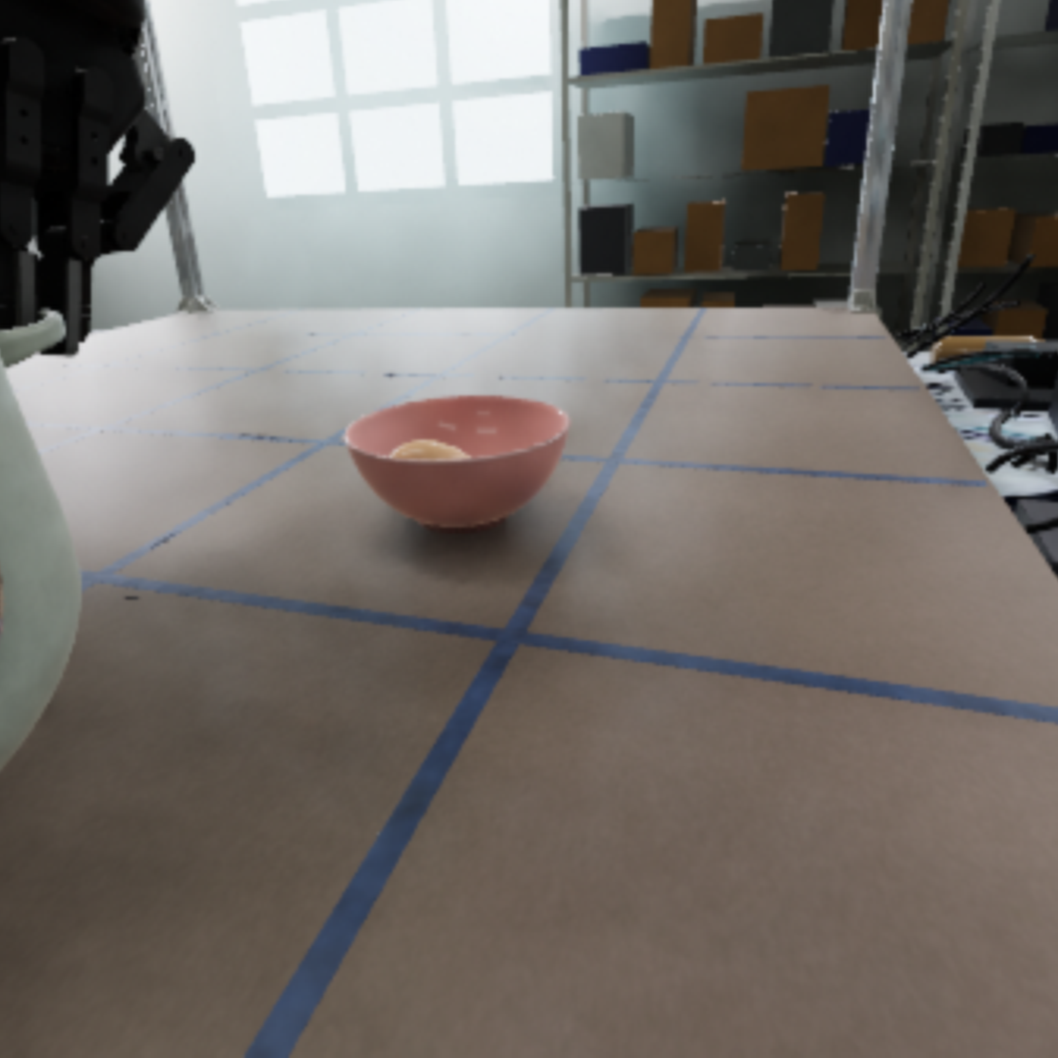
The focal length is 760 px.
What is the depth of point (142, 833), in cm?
24.7
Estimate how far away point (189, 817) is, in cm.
25.2
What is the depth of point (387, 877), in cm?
22.6
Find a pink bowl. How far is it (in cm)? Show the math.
Location: (463, 497)
Edges: (354, 464), (558, 464)
Apparent span = 558 - 354 = 204 px
Actual span ≈ 11.3 cm
Depth = focal length · actual span / apparent span = 760 · 11.3 / 204 = 42.1 cm
